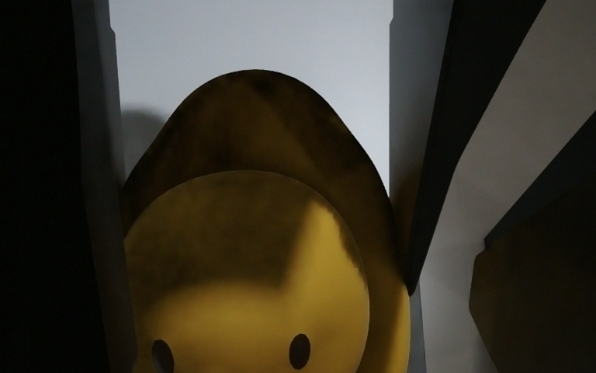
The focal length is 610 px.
Compared with the fingertips, pixel (390, 186) sits off to the side by 3 cm to the right.
To bring the jaws onto pixel (393, 47) vertically in the wrist view, the gripper should travel 3 cm up.
To face pixel (463, 73) head-on, the hand should translate 3 cm to the right and 4 cm up.
Ignoring sideways offset, pixel (390, 186) is ahead of the fingertips along the gripper's axis by 4 cm.
The lateral shift required before the jaws line up with pixel (393, 47) is 3 cm to the right.
